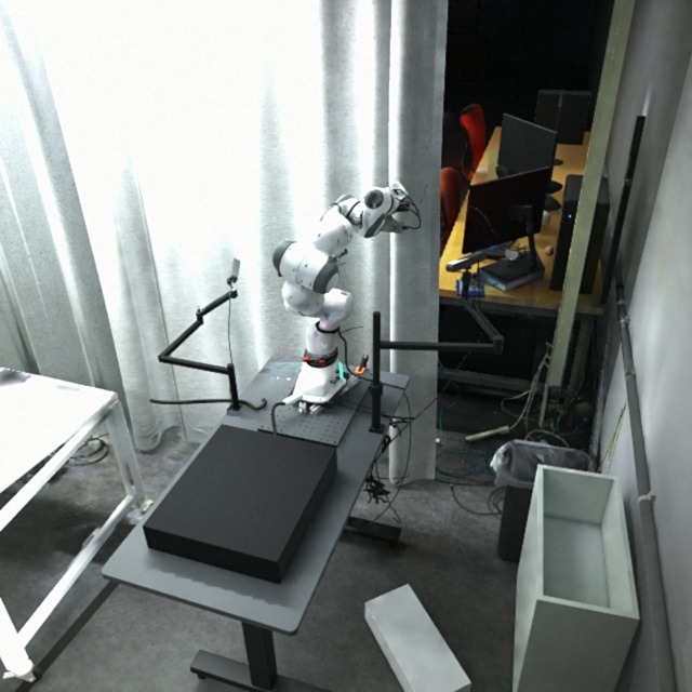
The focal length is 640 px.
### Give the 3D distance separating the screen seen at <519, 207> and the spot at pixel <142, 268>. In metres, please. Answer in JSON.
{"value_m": 1.95}

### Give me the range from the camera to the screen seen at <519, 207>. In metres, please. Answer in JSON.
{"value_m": 3.33}

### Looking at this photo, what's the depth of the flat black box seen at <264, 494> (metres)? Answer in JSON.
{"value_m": 1.93}

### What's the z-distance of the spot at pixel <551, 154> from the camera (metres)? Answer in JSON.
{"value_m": 3.91}

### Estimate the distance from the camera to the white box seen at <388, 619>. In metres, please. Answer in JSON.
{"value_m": 2.56}

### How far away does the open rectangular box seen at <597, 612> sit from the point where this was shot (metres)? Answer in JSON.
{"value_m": 1.95}

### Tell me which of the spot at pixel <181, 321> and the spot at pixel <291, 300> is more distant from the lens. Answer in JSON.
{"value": "spot at pixel <181, 321>"}

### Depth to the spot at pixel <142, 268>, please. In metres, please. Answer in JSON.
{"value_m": 3.25}

